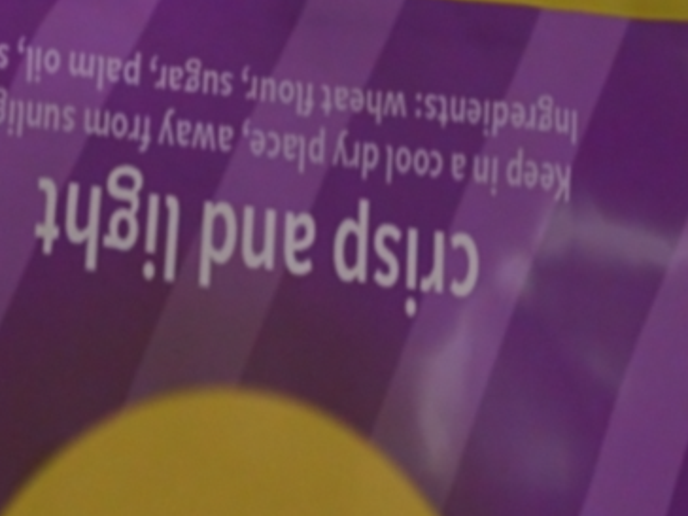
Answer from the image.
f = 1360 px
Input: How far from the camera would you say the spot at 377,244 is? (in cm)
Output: Roughly 8cm
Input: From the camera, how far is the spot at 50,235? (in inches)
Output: Roughly 3in
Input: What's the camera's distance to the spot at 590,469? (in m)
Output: Roughly 0.08m
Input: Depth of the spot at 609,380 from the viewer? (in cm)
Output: Roughly 8cm
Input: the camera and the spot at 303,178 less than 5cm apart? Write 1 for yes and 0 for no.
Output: 0
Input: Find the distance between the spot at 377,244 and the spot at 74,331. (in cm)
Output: Roughly 2cm
